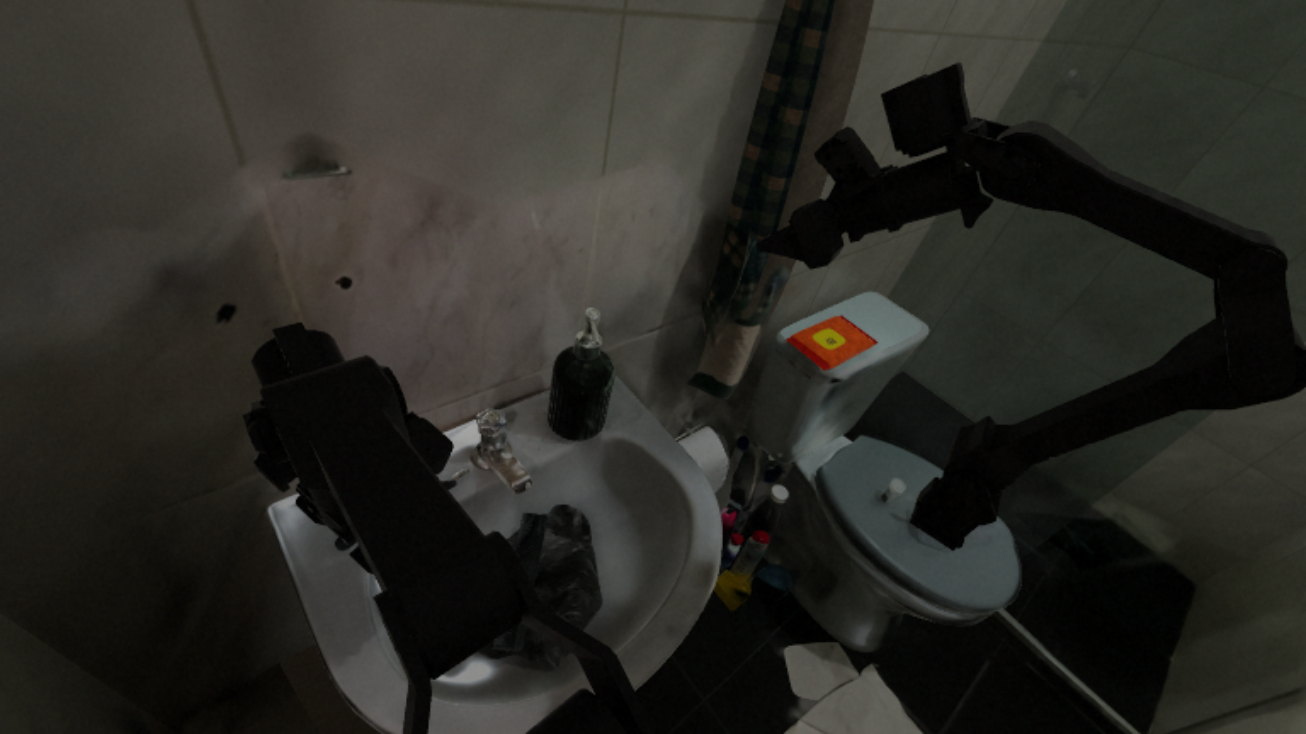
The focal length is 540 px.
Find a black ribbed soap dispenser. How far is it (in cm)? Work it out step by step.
Pixel: (575, 412)
Edge pixels: (551, 391), (610, 398)
Apparent size = √((610 − 551)² + (398 − 391)²) = 59 px
Actual size ≈ 7.2 cm
Distance = focal length × actual size ÷ apparent size = 540 × 7.2 ÷ 59 = 65.9 cm
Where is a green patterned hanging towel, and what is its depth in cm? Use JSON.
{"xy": [796, 89], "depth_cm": 59.0}
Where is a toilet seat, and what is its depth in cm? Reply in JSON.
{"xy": [864, 554], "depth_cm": 112.3}
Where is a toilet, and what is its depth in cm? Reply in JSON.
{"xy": [844, 614], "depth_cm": 134.5}
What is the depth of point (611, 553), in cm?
71.6
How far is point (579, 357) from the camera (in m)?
0.623
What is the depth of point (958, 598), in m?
1.049
